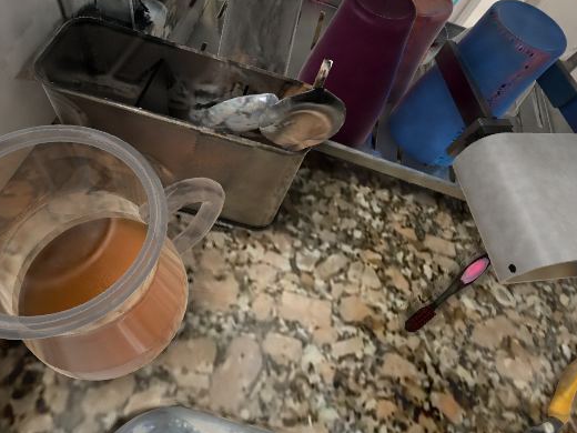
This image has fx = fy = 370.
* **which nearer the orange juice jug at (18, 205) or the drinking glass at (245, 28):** the orange juice jug
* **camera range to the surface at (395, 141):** 392 millimeters
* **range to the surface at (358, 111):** 322 millimeters
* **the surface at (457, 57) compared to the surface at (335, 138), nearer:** the surface at (457, 57)
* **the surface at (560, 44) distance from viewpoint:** 284 millimeters
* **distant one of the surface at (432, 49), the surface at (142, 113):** the surface at (432, 49)
